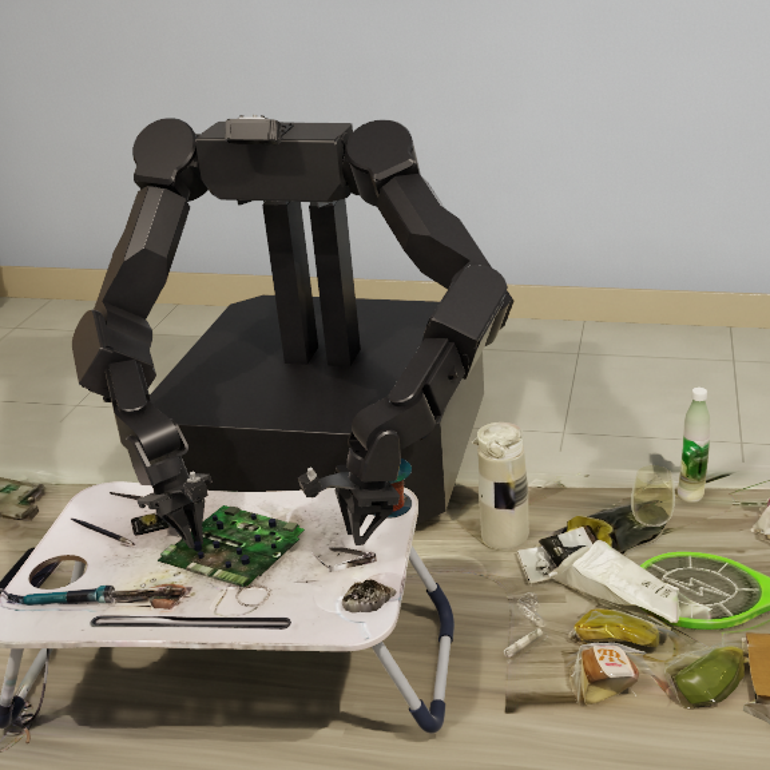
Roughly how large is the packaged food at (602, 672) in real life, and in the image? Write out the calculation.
Physical span ≈ 12.7 cm
Edge pixels: (569, 683), (644, 660)
Apparent span = sqrt((644 - 569)^2 + (683 - 660)^2) = 78 px
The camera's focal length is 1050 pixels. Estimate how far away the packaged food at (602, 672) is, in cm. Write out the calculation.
Depth = focal length * physical span / apparent span = 1050 * 12.7 / 78 = 171.0 cm
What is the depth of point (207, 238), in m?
2.990
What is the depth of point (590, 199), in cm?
276.7
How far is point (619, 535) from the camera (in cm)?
204.3
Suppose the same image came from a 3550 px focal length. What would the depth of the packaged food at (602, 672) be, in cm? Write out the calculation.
Depth = focal length * physical span / apparent span = 3550 * 12.7 / 78 = 578.0 cm
